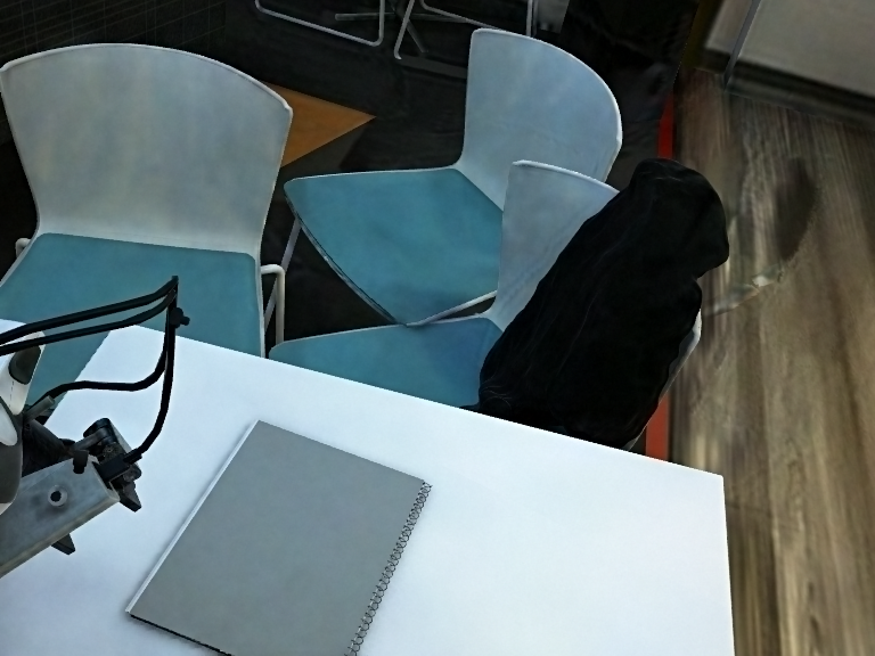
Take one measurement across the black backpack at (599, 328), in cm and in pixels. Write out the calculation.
Real size ≈ 42.0 cm
Edge pixels: (549, 424), (685, 167)
Apparent size = √((685 − 549)² + (424 − 167)²) = 291 px
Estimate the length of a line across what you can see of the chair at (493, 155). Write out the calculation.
Real size ≈ 62.4 cm
Edge pixels: (341, 278), (596, 73)
Apparent size = √((596 − 341)² + (278 − 73)²) = 327 px
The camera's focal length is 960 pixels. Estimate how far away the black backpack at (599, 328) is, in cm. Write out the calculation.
Depth = focal length × real size ÷ apparent size = 960 × 42.0 ÷ 291 = 138.6 cm
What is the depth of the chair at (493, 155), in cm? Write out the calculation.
Depth = focal length × real size ÷ apparent size = 960 × 62.4 ÷ 327 = 183.2 cm
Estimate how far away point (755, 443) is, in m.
2.270
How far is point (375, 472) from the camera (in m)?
1.051
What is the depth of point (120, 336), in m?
1.154
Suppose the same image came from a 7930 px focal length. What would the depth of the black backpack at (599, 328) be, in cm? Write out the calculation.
Depth = focal length × real size ÷ apparent size = 7930 × 42.0 ÷ 291 = 1144.5 cm
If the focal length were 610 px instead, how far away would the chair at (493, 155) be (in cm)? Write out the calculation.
Depth = focal length × real size ÷ apparent size = 610 × 62.4 ÷ 327 = 116.4 cm
